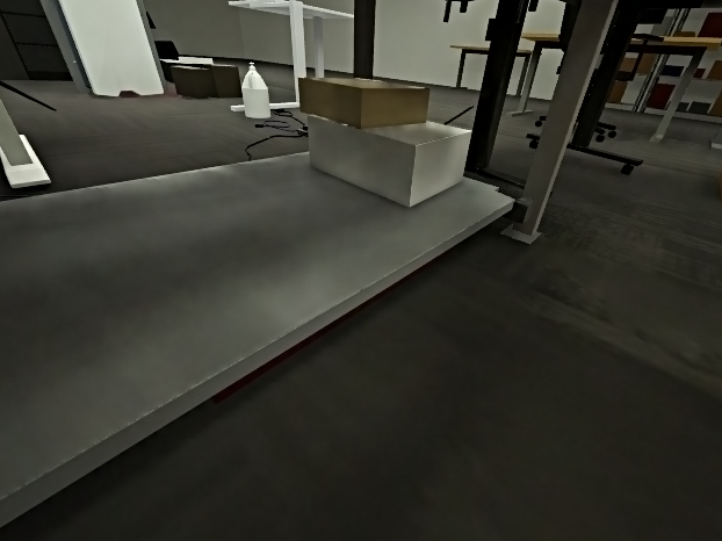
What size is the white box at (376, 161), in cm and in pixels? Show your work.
Real size ≈ 45.7 cm
Opposite edges: (309, 157), (465, 167)
Size in the image = √((465 − 309)² + (167 − 157)²) = 156 px
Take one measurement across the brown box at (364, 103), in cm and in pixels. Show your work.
Real size ≈ 37.1 cm
Opposite edges: (299, 96), (427, 110)
Size in the image = √((427 − 299)² + (110 − 96)²) = 129 px
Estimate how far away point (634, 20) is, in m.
1.446
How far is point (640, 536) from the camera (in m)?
0.347
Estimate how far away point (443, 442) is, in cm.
41.6
